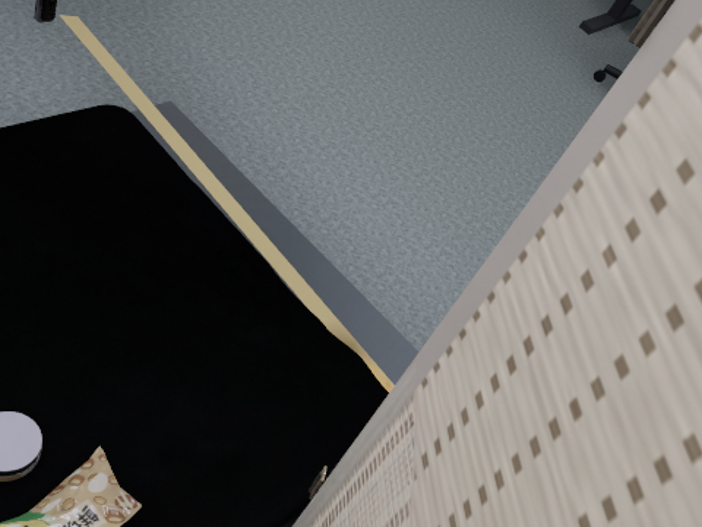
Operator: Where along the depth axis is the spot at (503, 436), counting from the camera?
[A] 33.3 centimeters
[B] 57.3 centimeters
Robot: [B]
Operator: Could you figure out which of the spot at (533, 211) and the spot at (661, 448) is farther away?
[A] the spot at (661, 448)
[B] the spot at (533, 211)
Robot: [B]
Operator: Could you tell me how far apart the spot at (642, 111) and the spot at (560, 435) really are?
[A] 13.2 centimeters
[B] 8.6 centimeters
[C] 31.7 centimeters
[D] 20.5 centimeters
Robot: [D]
